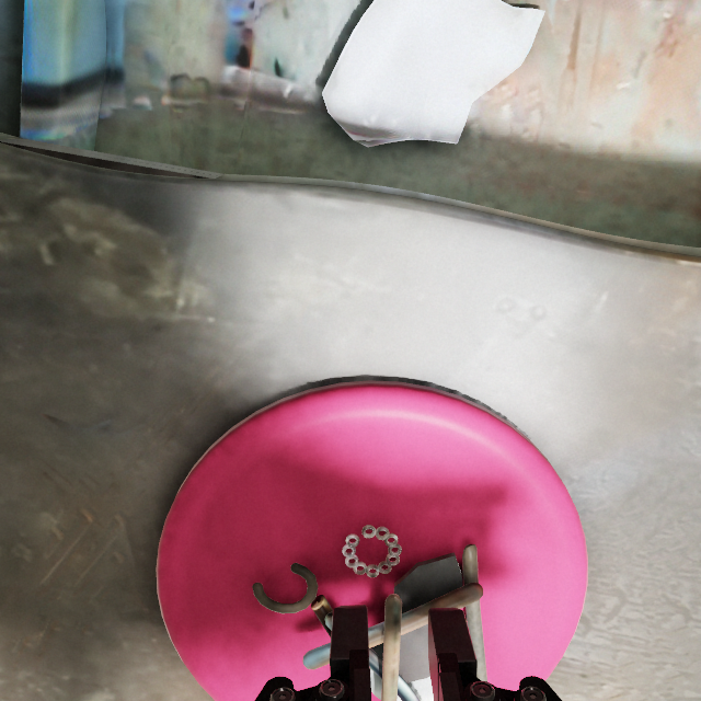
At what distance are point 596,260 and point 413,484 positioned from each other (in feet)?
0.249

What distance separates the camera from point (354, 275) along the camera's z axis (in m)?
0.181

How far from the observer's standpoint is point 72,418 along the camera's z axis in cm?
19.2

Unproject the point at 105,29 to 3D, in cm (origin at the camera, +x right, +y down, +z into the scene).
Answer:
(-8.0, -10.5, 22.8)

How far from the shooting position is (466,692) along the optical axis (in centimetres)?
14.1

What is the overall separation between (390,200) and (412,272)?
1.9cm

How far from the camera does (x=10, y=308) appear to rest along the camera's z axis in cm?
18.3

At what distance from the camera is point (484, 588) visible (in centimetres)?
19.9

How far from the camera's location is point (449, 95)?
0.238 m

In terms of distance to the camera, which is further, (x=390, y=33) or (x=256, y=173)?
(x=256, y=173)

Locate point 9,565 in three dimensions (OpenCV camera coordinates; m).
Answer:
(-0.101, 0.063, 0.207)

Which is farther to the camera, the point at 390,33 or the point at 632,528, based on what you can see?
the point at 390,33

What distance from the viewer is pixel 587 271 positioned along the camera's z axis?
181 mm

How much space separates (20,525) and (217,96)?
6.23 inches

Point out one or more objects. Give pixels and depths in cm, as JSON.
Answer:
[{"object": "white scrap", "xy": [448, 65], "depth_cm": 23.6}, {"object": "small rod", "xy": [389, 613], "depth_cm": 17.9}]

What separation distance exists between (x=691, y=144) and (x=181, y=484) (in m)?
0.217

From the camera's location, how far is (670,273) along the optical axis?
181 millimetres

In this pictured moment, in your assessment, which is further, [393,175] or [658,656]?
[393,175]
